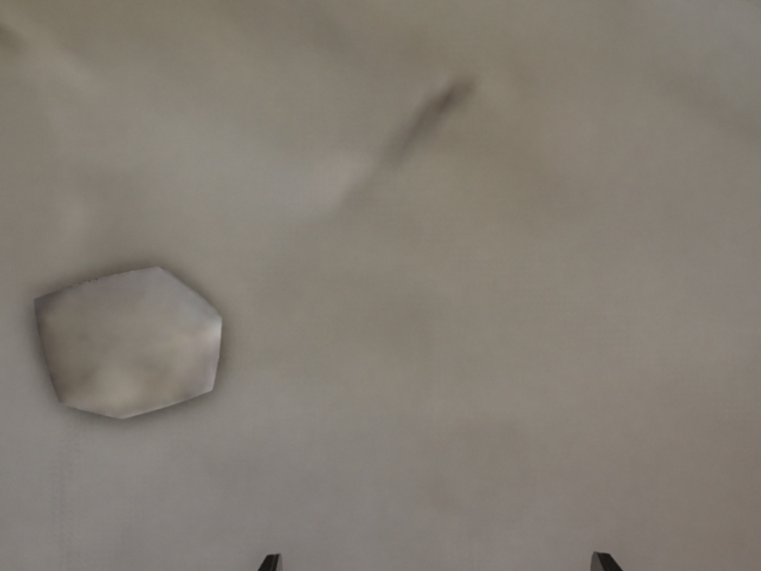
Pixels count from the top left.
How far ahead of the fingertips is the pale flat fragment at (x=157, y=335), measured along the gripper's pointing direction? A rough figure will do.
5 cm forward.
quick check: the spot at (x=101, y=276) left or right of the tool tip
It's left for the spot at (x=101, y=276).
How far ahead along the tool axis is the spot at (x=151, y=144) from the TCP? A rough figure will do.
Roughly 7 cm.
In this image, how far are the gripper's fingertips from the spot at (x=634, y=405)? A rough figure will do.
Close to 7 cm.
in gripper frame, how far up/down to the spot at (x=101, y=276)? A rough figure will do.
In gripper coordinates, the vertical correction needed to align with the spot at (x=101, y=276) is 2 cm up.
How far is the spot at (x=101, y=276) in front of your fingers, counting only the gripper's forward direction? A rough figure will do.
6 cm forward.
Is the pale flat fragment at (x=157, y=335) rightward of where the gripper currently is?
no
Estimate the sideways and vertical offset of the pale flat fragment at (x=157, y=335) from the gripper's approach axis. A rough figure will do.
The gripper should go 5 cm left and 1 cm up.
